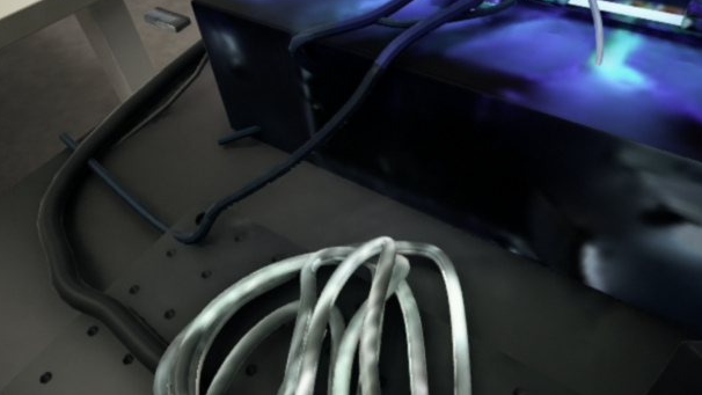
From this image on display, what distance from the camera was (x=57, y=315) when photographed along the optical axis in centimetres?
23.6

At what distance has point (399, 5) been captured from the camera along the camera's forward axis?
0.687ft

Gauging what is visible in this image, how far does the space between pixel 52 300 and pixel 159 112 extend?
0.484 feet

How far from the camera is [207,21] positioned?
253 mm

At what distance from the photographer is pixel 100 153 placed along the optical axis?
1.024ft

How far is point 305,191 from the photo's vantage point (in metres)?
0.282

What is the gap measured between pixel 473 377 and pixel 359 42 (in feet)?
0.515

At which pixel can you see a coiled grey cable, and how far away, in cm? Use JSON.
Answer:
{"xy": [394, 272], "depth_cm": 20.2}

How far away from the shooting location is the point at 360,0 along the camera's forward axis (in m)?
0.241

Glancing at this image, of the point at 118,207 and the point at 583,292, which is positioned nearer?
the point at 583,292

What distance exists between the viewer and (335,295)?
0.188 meters

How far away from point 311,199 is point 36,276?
157 mm

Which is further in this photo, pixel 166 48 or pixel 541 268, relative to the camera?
pixel 166 48

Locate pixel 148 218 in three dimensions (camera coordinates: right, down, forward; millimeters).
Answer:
(-115, 12, 261)

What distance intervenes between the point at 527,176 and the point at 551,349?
0.081 m

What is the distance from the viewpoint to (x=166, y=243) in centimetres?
24.6

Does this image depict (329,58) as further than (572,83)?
Yes

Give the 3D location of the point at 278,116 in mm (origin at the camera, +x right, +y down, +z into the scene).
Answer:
(-44, -49, 279)
